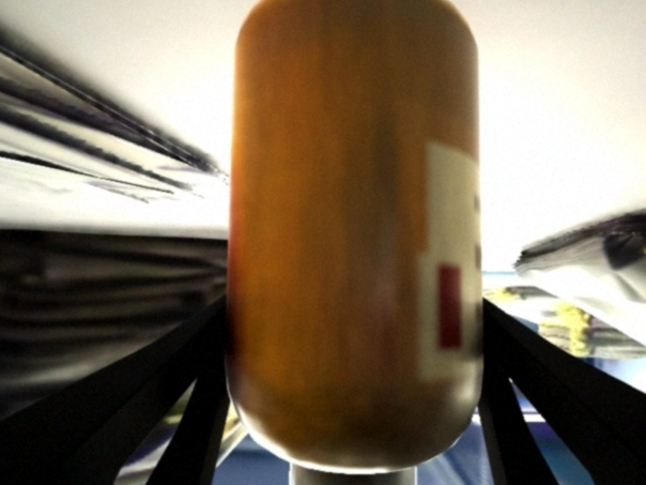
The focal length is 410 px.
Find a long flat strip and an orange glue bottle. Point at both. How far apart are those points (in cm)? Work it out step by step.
Long flat strip: at (47, 150), depth ≈ 23.5 cm
Orange glue bottle: at (391, 114), depth ≈ 8.2 cm
Gap across the image ≈ 18.5 cm
Depth gap = 23.5 - 8.2 = 15.3 cm
Total distance = √(gap across the image² + depth gap²) = √(18.5² + 15.3²) = 24.0 cm
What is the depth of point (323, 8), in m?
0.084
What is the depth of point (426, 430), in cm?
8.2
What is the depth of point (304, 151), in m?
0.083
